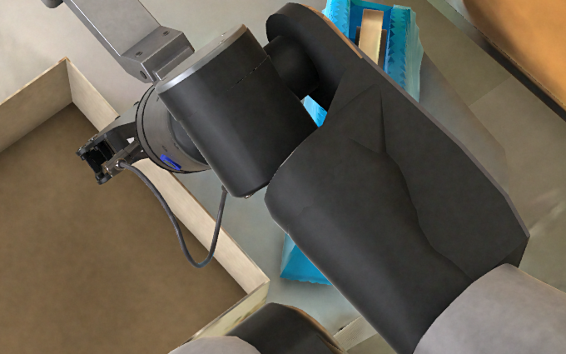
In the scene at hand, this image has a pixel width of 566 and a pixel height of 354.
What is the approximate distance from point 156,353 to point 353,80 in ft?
1.11

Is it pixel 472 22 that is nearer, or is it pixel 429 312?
pixel 429 312

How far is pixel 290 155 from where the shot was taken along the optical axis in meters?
1.08

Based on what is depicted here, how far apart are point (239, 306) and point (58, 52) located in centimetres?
24.9

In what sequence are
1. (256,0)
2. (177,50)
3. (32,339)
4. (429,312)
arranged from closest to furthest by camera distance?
(429,312)
(177,50)
(32,339)
(256,0)

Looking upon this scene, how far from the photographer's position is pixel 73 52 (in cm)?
145.7

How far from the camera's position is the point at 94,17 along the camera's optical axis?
3.921 feet

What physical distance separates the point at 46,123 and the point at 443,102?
0.27m

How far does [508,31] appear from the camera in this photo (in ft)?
4.61

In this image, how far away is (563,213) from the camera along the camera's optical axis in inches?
84.86

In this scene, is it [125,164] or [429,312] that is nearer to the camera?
[429,312]

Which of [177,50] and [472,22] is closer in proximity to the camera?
[177,50]

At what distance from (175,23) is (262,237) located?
169mm

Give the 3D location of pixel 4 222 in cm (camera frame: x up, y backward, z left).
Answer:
(-3.0, -140.3, 18.3)

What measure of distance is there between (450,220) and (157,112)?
0.20m

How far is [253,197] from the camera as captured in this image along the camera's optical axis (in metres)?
1.42

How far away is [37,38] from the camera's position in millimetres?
1461

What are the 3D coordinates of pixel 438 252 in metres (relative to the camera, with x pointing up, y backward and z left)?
(-0.037, -1.054, -0.076)

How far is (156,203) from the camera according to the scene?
1.41m

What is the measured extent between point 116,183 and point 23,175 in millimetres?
62

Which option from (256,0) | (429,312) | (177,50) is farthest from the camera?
(256,0)

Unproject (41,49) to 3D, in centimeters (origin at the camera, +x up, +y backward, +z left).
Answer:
(8.7, -145.7, 16.6)

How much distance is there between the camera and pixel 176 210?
139.5cm
